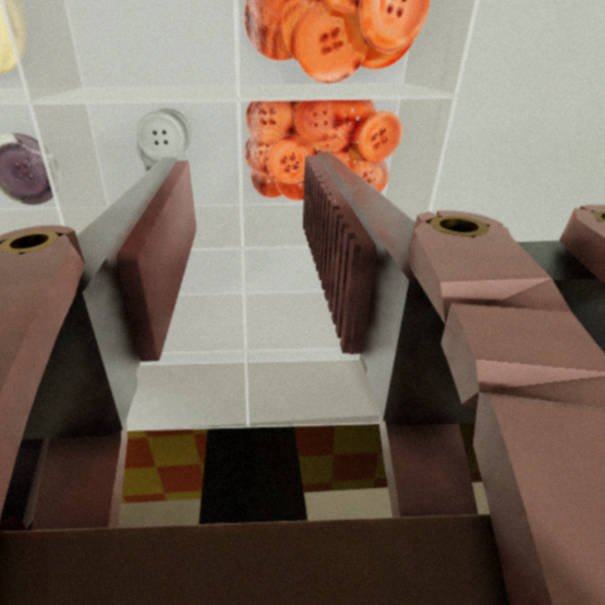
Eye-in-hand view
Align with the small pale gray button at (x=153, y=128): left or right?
Left.
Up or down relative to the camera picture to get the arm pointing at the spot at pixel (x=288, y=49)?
Up.
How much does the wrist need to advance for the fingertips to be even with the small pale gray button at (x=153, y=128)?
About 5.3 cm.
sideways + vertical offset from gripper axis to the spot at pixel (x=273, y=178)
1.0 cm to the right / 1.2 cm down.
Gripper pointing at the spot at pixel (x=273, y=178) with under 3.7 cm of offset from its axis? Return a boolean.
True
